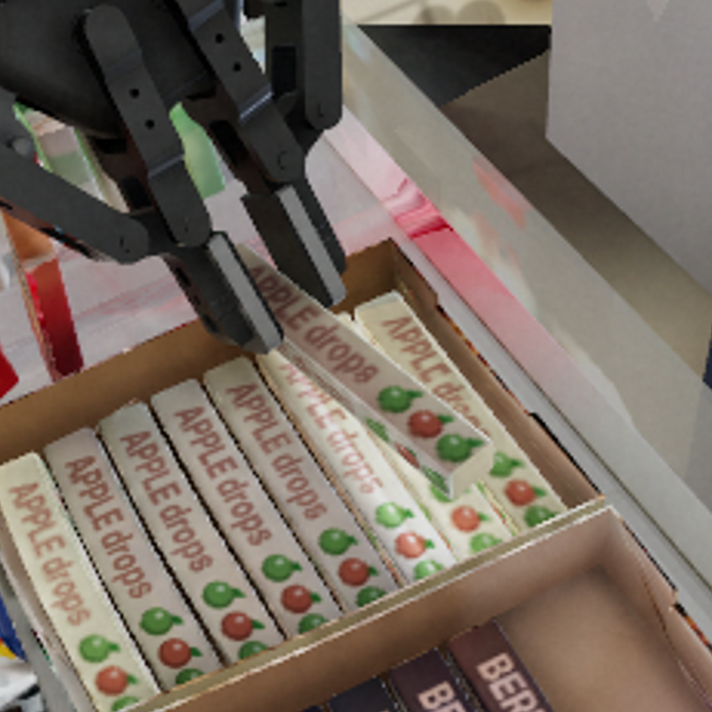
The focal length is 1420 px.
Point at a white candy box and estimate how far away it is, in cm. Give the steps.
Location: (319, 346)
Edge pixels: (329, 395), (372, 345)
Span in the image = √((372 - 329)² + (395 - 345)²) = 66 px
Actual span ≈ 1.8 cm
Depth = focal length × actual span / span in the image = 1420 × 1.8 / 66 = 38.7 cm
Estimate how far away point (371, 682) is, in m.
0.378
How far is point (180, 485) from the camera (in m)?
0.431
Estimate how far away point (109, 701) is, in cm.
38.7
